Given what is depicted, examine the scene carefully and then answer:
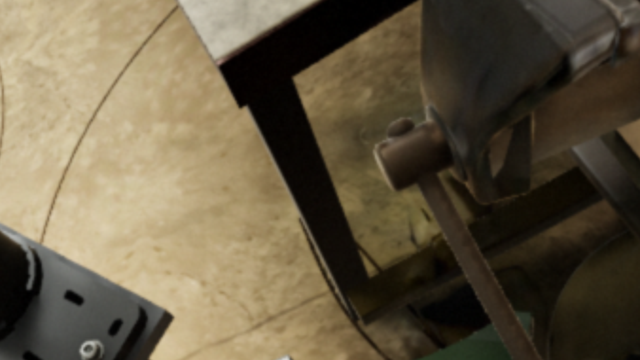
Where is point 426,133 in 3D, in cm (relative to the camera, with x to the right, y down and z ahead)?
(6.0, -2.6, 41.4)

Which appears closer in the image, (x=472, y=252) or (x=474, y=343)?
(x=472, y=252)

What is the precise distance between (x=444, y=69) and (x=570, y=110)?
68mm

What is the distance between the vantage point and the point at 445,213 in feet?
1.36

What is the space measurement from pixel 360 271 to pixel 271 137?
0.45 m

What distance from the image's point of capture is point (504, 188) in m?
0.42

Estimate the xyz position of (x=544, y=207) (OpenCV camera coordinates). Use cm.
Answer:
(38.0, 5.1, 126.7)

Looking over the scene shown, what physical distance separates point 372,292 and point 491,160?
0.88 m

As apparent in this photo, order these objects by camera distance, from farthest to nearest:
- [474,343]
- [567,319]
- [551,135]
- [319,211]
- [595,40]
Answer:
[567,319] → [319,211] → [474,343] → [551,135] → [595,40]

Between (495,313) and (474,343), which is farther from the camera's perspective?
(474,343)

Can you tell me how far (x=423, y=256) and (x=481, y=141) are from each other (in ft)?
2.99

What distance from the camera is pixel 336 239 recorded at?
1.11 meters

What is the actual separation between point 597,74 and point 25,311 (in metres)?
0.33

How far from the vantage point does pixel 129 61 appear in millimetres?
1922

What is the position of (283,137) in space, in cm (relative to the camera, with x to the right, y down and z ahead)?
(-4.8, -5.2, 86.6)

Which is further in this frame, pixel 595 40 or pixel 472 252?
pixel 472 252

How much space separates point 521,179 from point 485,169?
26mm

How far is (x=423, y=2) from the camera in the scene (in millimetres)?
387

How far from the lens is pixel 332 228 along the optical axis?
3.534 feet

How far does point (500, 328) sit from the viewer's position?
1.325ft

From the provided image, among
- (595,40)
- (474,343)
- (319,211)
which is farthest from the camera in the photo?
(319,211)

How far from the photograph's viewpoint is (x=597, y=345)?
46.66 inches

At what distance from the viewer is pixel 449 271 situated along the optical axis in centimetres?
124.7
